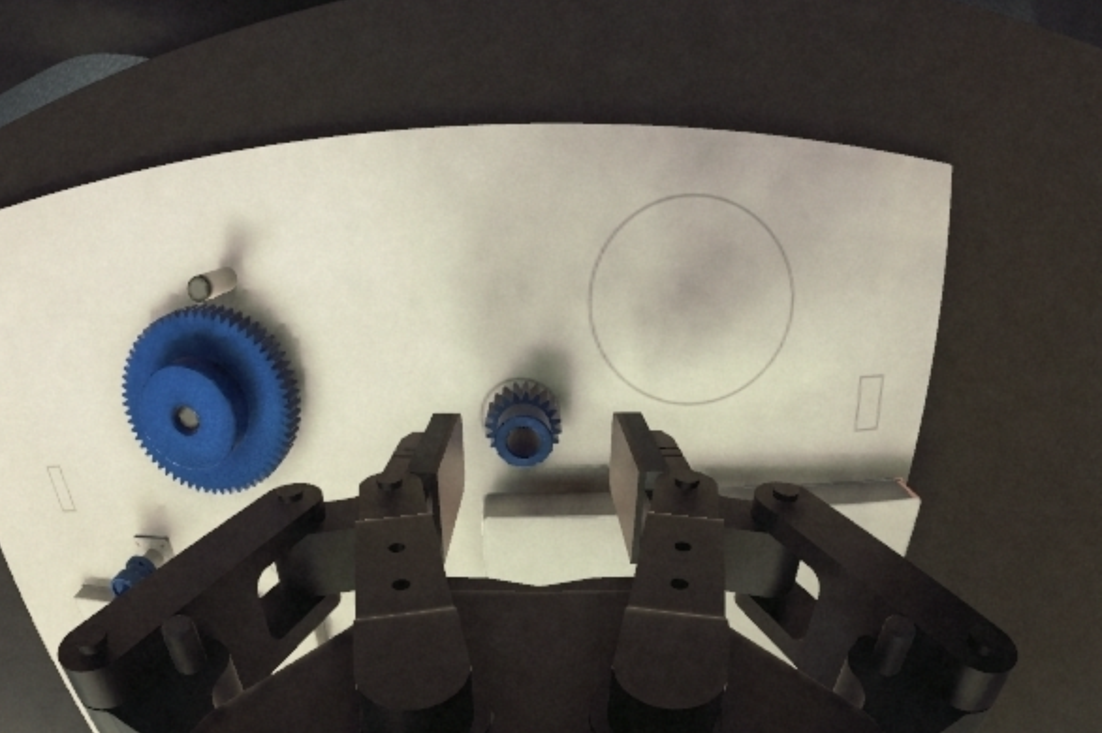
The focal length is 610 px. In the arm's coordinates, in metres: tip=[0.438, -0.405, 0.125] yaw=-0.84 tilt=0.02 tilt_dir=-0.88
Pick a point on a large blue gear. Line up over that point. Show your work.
Large blue gear: at (241, 393)
Spot straight below the gripper: (534, 410)
Offset right in the picture ≈ -0.087 m
Offset up in the picture ≈ 0.011 m
Picture right, in the arm's axes = (cos(yaw), sin(yaw)) = (cos(-0.84), sin(-0.84)) = (0.667, -0.745)
Picture up, in the arm's axes = (-sin(yaw), cos(yaw)) = (0.745, 0.667)
Move = offset right × picture right + offset up × picture up = -0.087 × (0.667, -0.745) + 0.011 × (0.745, 0.667) = (-0.050, 0.072) m
New position = tip + move = (0.438, -0.405) + (-0.050, 0.072) = (0.388, -0.333) m
Length of the move = √((-0.050)² + 0.072²) = 0.088 m
Lined up to begin with (within 0.02 m)? 0.088 ≥ 0.02, so no
